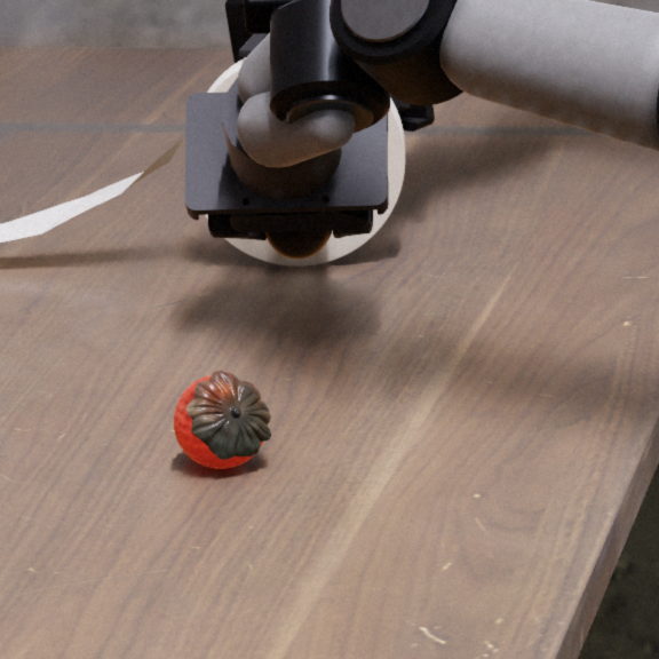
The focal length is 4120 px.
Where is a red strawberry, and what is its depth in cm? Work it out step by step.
Position in the image: (227, 427)
Edge pixels: (195, 382), (247, 461)
Size in pixels = sqrt((247 - 195)^2 + (461 - 382)^2) = 95 px
True size ≈ 4.4 cm
Depth = focal length * true size / size in pixels = 4120 * 4.4 / 95 = 190.8 cm
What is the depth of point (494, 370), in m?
2.033
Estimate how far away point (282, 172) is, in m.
2.038
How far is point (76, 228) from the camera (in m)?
2.330
